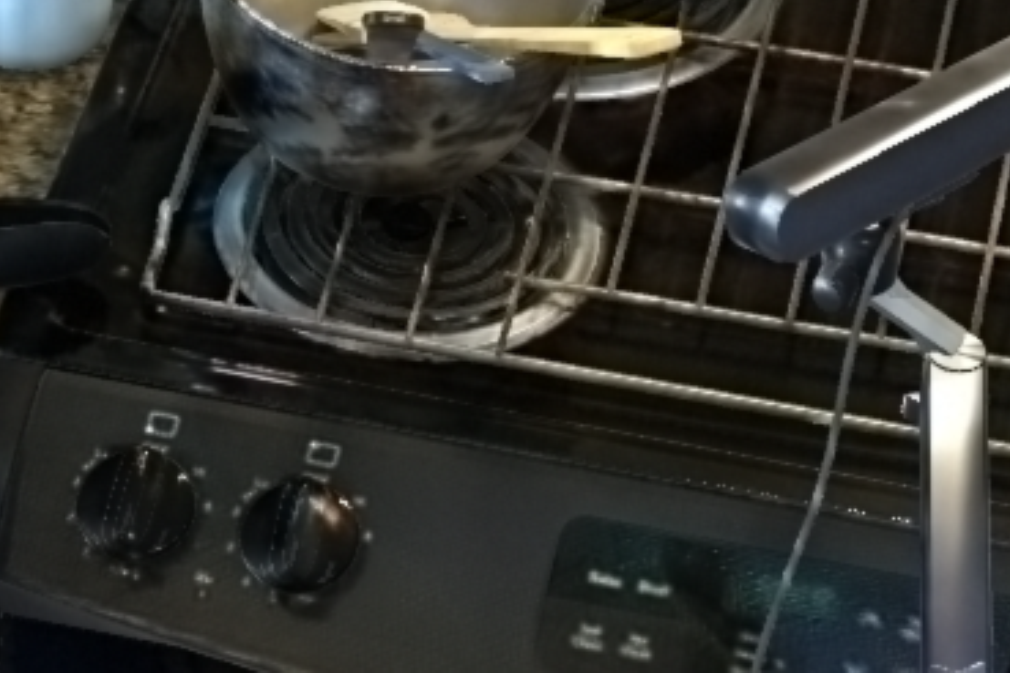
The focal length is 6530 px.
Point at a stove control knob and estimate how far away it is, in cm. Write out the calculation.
Location: (143, 523)
Edge pixels: (95, 547), (177, 465)
Apparent size = sqrt((177 - 95)^2 + (547 - 465)^2) = 116 px
Physical size ≈ 5.4 cm
Distance = focal length * physical size / apparent size = 6530 * 5.4 / 116 = 304.0 cm
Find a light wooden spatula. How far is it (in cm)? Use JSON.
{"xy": [559, 36], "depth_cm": 300.7}
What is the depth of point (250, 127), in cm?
310.2
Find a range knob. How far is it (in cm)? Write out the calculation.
Location: (283, 556)
Edge pixels: (257, 579), (341, 495)
Apparent size = sqrt((341 - 257)^2 + (579 - 495)^2) = 119 px
Physical size ≈ 5.5 cm
Distance = focal length * physical size / apparent size = 6530 * 5.5 / 119 = 301.8 cm
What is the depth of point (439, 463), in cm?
301.6
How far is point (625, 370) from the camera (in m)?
3.078
